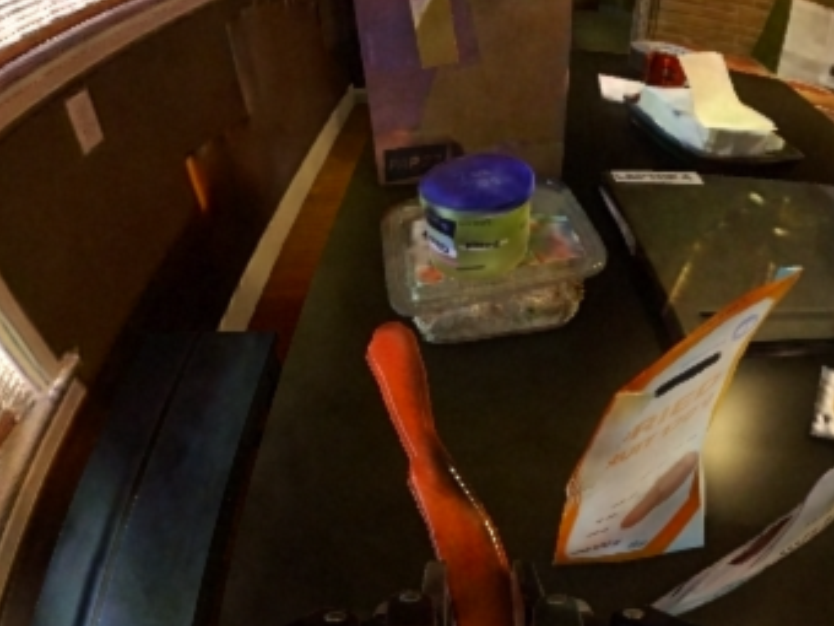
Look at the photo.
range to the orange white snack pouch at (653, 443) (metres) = 0.225
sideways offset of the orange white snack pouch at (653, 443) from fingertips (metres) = 0.080 to the right
